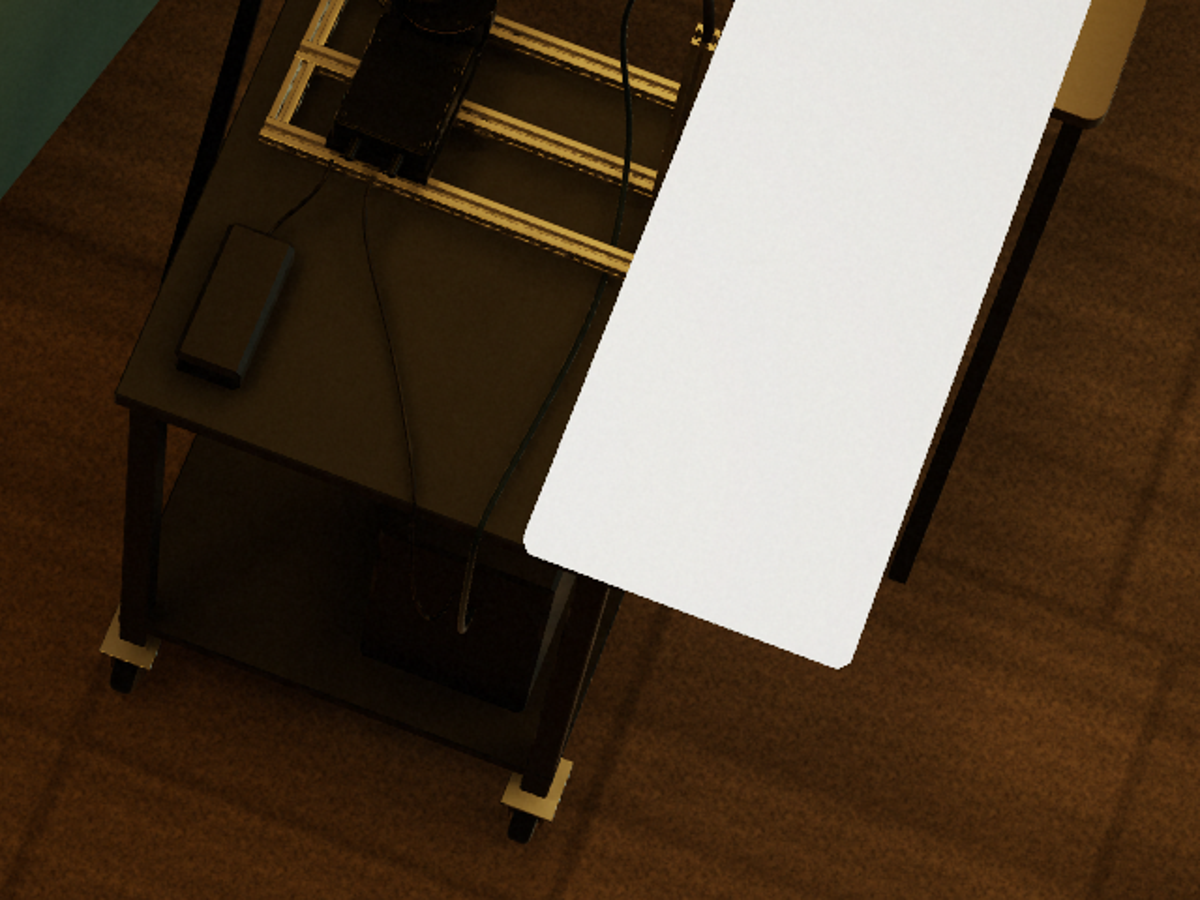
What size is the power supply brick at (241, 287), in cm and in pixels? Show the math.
Actual size ≈ 14.3 cm
Opposite edges: (203, 378), (265, 232)
Size in pixels = √((265 − 203)² + (378 − 232)²) = 159 px
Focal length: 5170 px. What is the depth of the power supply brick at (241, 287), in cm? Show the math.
Depth = focal length × actual size ÷ size in pixels = 5170 × 14.3 ÷ 159 = 465.0 cm
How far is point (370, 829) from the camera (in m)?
5.108
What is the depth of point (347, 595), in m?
5.042
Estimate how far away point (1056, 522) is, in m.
5.293
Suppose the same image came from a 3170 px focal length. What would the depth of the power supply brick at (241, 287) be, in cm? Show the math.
Depth = focal length × actual size ÷ size in pixels = 3170 × 14.3 ÷ 159 = 285.1 cm
